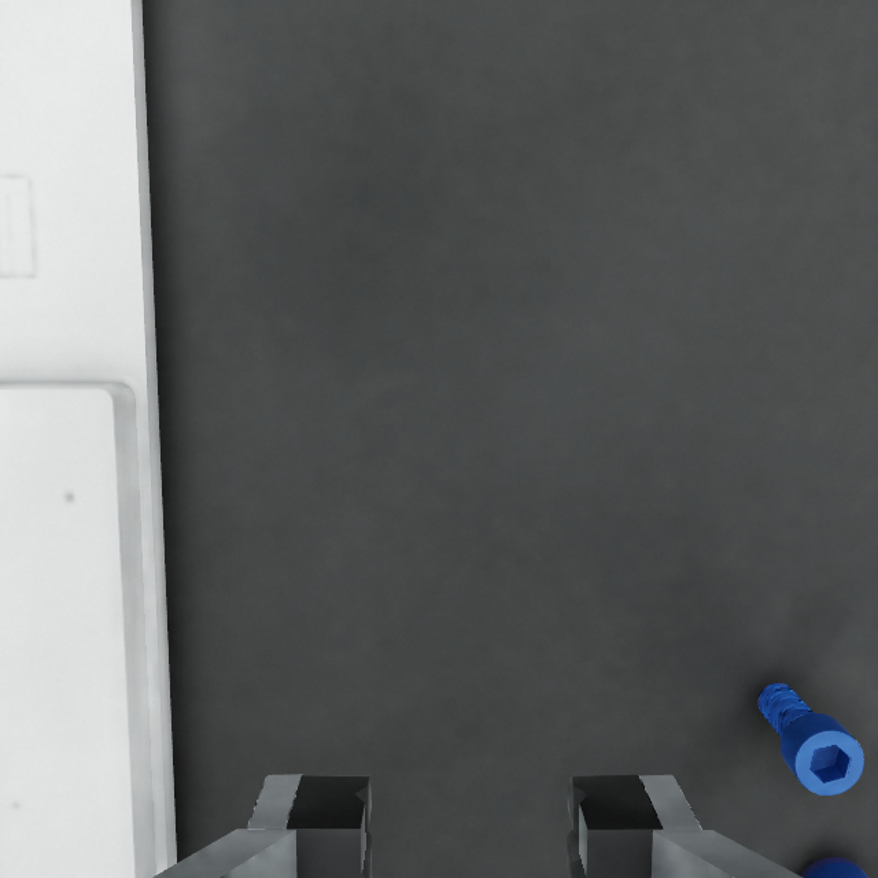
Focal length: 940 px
- How far forward of the tool tip is the small blue fastener at (822, 756), along the tool axis (cm)? Digits only.
= 4.0
- Compared with the jaws, is the small blue fastener at (822, 756) on the left or the right?
= right
- Vertically, in the gripper's view, how far is the spot at pixel (480, 335) from the jaws' center line (cm)?
= 6.9 up
- How far does the hand have to reach forward to get level with the spot at pixel (875, 435) (cm)? Digits only.
= 6.5
- Seen from my wrist camera, is the spot at pixel (875, 435) above or below my line, and how far (cm)?
= 4.8 up
